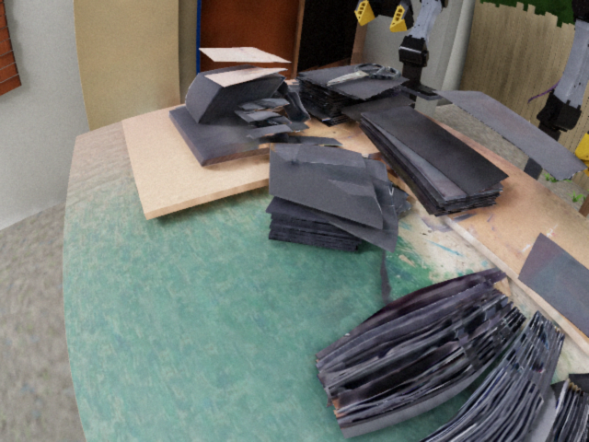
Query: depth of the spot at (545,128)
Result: About 50.3 cm.
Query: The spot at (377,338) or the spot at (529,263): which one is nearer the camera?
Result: The nearer one is the spot at (377,338).
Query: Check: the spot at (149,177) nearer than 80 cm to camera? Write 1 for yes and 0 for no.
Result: 1
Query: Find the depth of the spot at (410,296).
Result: Close to 29.1 cm.
